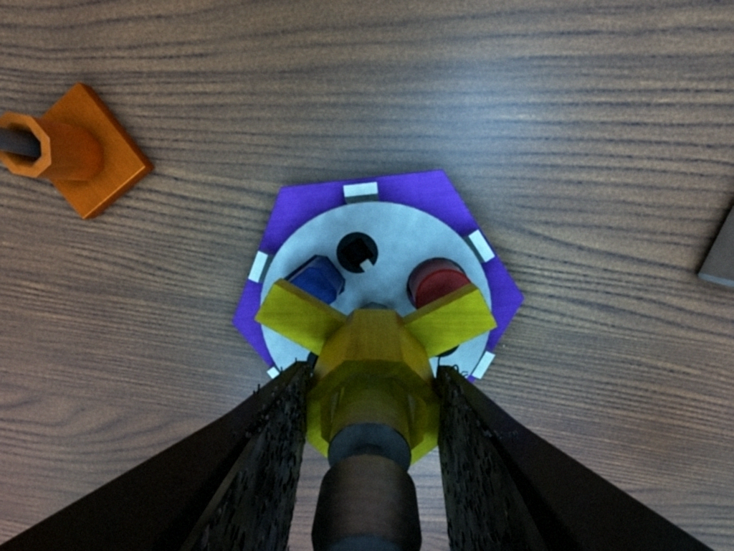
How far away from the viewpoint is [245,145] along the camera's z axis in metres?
0.169

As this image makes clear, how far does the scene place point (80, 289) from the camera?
0.193 meters

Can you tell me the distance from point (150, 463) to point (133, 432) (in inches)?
9.15

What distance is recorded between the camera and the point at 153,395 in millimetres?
210

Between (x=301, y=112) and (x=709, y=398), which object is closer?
(x=301, y=112)

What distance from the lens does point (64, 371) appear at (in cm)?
20.8

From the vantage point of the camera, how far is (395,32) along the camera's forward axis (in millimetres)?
153

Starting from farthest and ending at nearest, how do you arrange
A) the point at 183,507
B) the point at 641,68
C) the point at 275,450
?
1. the point at 641,68
2. the point at 275,450
3. the point at 183,507

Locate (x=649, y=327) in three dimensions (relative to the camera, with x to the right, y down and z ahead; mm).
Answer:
(168, 31, 185)

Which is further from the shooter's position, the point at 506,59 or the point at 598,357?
the point at 598,357

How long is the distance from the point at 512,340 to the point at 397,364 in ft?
0.456

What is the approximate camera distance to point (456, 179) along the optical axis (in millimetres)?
169

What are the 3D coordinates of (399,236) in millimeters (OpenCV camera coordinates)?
(15, -18, 145)

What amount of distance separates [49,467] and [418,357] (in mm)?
305

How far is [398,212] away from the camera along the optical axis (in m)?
0.143

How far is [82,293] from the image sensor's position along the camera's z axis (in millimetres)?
193

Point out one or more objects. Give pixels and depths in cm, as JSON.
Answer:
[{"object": "stand", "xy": [86, 150], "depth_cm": 15.4}, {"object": "yellow three-armed collar", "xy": [373, 332], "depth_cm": 9.6}]

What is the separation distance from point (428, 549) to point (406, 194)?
10.21 inches
